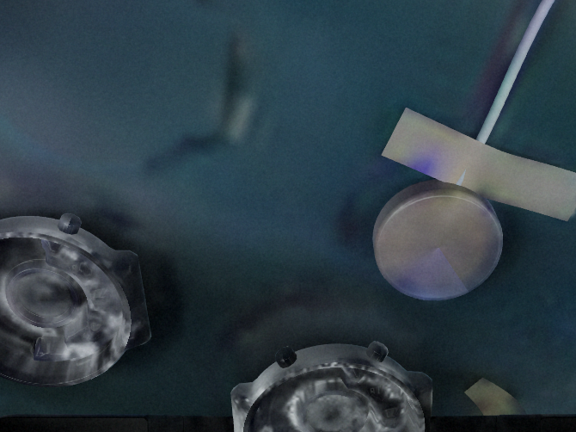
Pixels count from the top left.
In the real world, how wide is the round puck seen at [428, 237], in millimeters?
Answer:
30 millimeters
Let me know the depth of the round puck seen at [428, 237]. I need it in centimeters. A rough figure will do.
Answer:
18 centimeters
